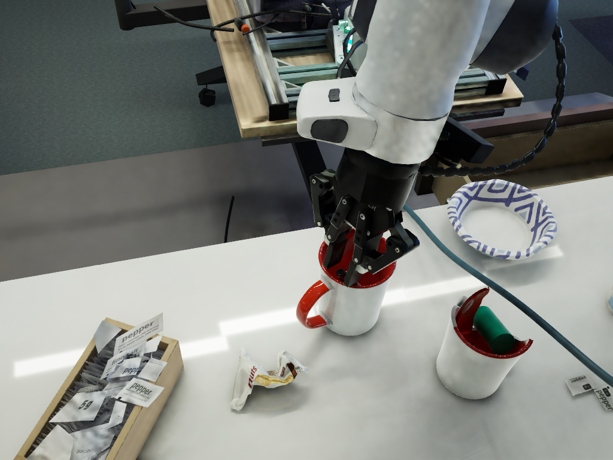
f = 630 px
* **the small packet at (x=606, y=401)–the spot at pixel (x=383, y=211) distance:** 0.381 m
* **the crumpled wrapper at (x=254, y=375)–the spot at pixel (x=577, y=169) distance:** 0.880 m
* **the patterned paper bowl at (x=476, y=215)–the spot at pixel (x=562, y=121) distance:** 0.392 m
* **the spot at pixel (x=570, y=263)–the spot at pixel (x=209, y=383) distance:** 0.521 m
